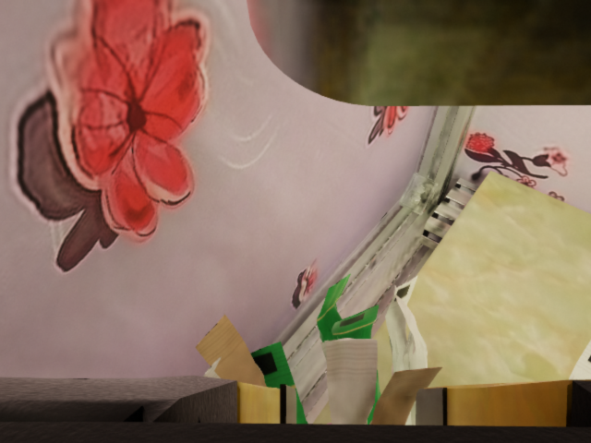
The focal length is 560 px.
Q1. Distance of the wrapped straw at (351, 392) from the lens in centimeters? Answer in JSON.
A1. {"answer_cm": 13.2}

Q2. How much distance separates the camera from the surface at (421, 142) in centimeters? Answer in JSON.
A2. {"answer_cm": 57.0}

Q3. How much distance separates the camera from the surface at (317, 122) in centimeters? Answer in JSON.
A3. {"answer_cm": 34.3}

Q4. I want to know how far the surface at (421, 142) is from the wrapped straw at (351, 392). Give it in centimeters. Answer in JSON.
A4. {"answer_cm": 46.9}

